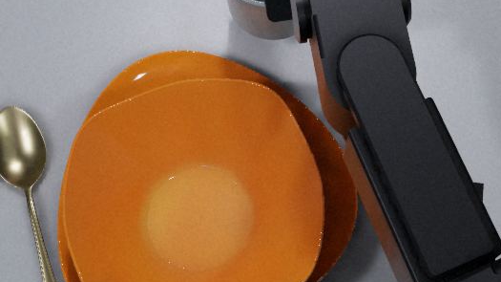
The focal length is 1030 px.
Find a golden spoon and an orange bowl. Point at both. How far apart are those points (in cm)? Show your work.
Golden spoon: at (26, 164), depth ≈ 86.4 cm
Orange bowl: at (198, 181), depth ≈ 84.7 cm
Offset in the image plane ≈ 14.6 cm
Depth offset = 86.4 - 84.7 = 1.7 cm
Total distance = √(offset in the image plane² + depth offset²) = √(14.6² + 1.7²) = 14.7 cm
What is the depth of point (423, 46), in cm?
91.8
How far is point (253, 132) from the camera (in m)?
0.833
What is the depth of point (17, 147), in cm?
86.9
